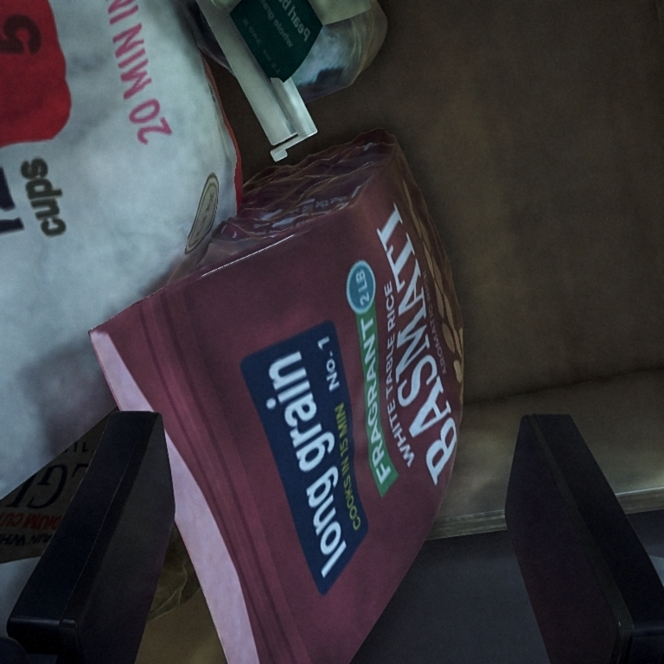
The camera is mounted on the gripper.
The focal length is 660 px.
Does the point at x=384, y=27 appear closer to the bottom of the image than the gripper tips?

no

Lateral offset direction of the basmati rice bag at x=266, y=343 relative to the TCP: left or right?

left

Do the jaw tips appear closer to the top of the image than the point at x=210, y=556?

yes

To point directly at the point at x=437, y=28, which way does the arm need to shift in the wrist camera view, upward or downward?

up

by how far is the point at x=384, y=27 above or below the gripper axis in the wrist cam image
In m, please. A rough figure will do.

up by 0.04 metres

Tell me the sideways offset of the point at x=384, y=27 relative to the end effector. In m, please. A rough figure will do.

right by 0.02 metres

